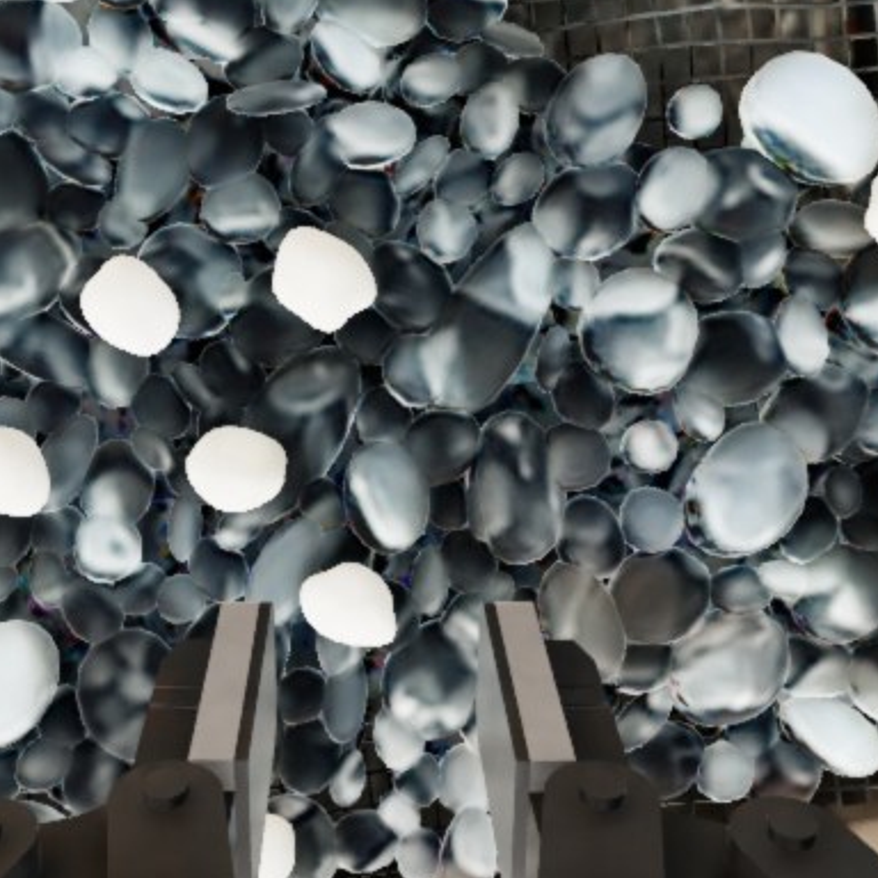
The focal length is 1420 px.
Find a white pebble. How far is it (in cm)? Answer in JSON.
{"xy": [236, 476], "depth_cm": 33.4}
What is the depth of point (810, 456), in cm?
35.4
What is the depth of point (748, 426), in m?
0.355
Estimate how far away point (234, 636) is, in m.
0.179
